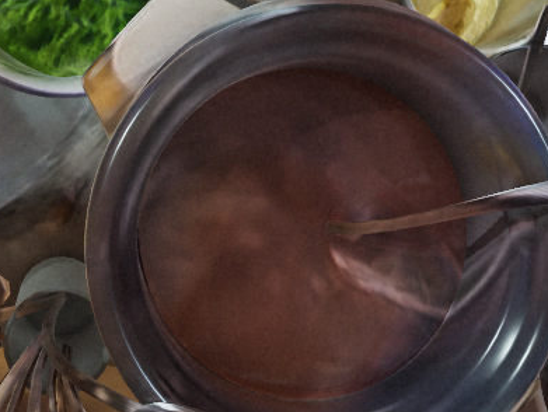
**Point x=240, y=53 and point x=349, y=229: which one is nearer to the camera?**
point x=240, y=53

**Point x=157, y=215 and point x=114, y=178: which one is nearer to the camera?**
point x=114, y=178

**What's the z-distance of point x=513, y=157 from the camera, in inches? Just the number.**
17.4

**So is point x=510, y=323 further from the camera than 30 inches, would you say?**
no

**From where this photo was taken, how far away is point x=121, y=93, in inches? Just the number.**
15.6

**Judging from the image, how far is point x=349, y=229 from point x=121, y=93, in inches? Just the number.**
6.2

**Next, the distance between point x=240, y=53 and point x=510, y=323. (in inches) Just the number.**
8.5

